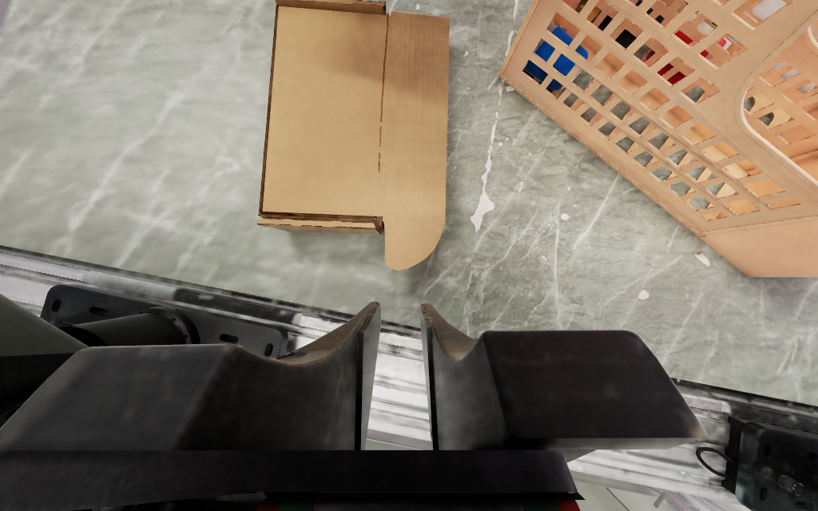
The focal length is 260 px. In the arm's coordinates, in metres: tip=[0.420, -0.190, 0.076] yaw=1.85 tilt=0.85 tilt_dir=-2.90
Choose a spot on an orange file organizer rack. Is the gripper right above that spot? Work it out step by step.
Orange file organizer rack: pixel (783, 236)
Where the gripper would land: (401, 288)
Offset right in the image ≈ 0.304 m
Offset up in the image ≈ 0.038 m
Image right, in the arm's axes = (cos(yaw), sin(yaw)) = (cos(1.85), sin(1.85)) = (-0.276, 0.961)
Image up, in the arm's axes = (-sin(yaw), cos(yaw)) = (-0.961, -0.276)
Move = offset right × image right + offset up × image up = 0.304 × (-0.276, 0.961) + 0.038 × (-0.961, -0.276) = (-0.120, 0.282) m
Goal = tip + move = (0.420, -0.190) + (-0.120, 0.282) = (0.300, 0.092) m
Distance to move = √((-0.120)² + 0.282²) = 0.306 m
Lined up (within 0.02 m)? 0.306 ≥ 0.02, so no
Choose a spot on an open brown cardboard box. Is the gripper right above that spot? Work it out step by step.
Open brown cardboard box: pixel (392, 61)
Where the gripper would land: (401, 288)
Offset right in the image ≈ -0.003 m
Offset up in the image ≈ 0.188 m
Image right, in the arm's axes = (cos(yaw), sin(yaw)) = (cos(1.85), sin(1.85)) = (-0.276, 0.961)
Image up, in the arm's axes = (-sin(yaw), cos(yaw)) = (-0.961, -0.276)
Move = offset right × image right + offset up × image up = -0.003 × (-0.276, 0.961) + 0.188 × (-0.961, -0.276) = (-0.180, -0.055) m
Goal = tip + move = (0.420, -0.190) + (-0.180, -0.055) = (0.240, -0.245) m
Distance to move = √((-0.180)² + (-0.055)²) = 0.188 m
Lined up (within 0.02 m)? 0.188 ≥ 0.02, so no
